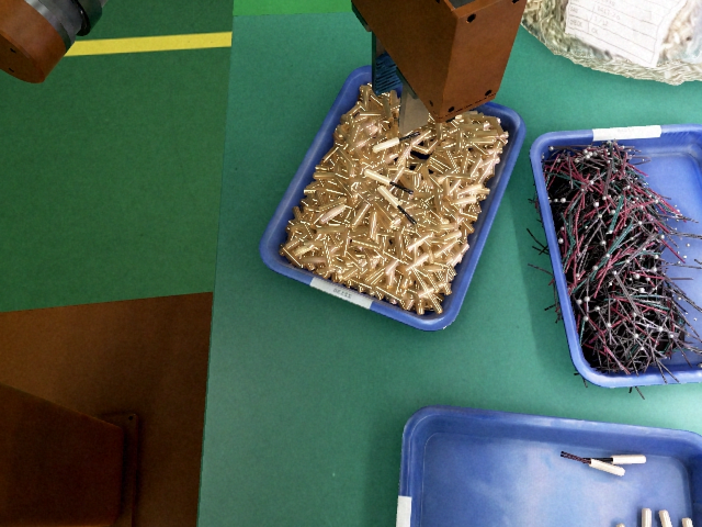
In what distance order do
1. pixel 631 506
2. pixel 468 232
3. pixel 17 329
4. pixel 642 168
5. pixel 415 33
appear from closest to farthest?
pixel 415 33
pixel 631 506
pixel 468 232
pixel 642 168
pixel 17 329

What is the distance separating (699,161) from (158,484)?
2.669 feet

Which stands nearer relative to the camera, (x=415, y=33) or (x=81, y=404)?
(x=415, y=33)

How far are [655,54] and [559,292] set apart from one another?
0.222 meters

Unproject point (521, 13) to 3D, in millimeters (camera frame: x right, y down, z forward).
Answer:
(90, -132, 315)

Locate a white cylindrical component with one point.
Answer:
(609, 469)

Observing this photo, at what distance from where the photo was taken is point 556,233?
0.484 m

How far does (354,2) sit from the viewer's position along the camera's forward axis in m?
0.410

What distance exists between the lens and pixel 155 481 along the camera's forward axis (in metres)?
0.893

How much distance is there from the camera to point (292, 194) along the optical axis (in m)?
0.495

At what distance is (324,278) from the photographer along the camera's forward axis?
47.1 cm

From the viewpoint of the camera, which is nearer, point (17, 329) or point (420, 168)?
point (420, 168)

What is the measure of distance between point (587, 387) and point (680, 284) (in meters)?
0.122

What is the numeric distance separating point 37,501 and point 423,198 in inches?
20.98

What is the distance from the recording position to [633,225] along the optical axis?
45.3 cm

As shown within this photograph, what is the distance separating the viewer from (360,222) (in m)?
0.479

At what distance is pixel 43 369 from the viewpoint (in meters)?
0.964

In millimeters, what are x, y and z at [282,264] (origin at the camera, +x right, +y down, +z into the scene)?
(-54, 0, 473)
